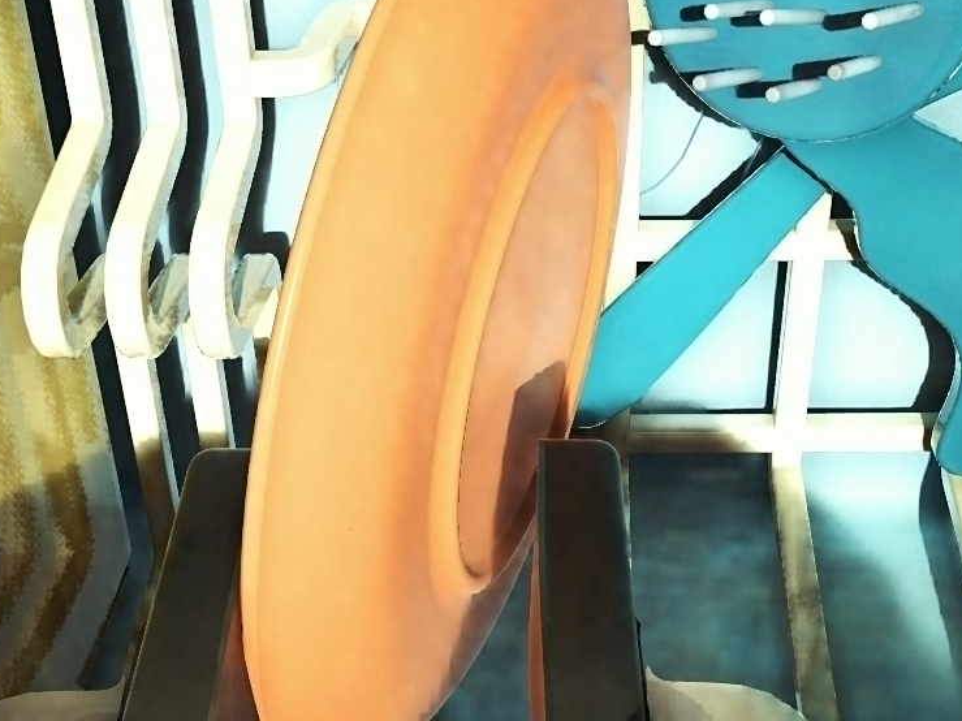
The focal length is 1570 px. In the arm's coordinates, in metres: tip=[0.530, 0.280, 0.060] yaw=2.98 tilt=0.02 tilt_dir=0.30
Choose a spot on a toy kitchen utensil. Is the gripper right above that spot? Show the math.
Toy kitchen utensil: pixel (857, 124)
Going straight down, the gripper lands at: (453, 140)
Gap right in the image ≈ 0.046 m
Gap up in the image ≈ 0.017 m
Image right, in the arm's axes = (cos(yaw), sin(yaw)) = (cos(2.98), sin(2.98)) = (-0.987, 0.161)
Image up, in the arm's axes = (-sin(yaw), cos(yaw)) = (-0.161, -0.987)
Move = gap right × image right + gap up × image up = 0.046 × (-0.987, 0.161) + 0.017 × (-0.161, -0.987) = (-0.048, -0.009) m
Goal = tip + move = (0.530, 0.280) + (-0.048, -0.009) = (0.482, 0.271) m
Length of the move = √((-0.048)² + (-0.009)²) = 0.049 m
Lined up (within 0.02 m)? 0.049 ≥ 0.02, so no
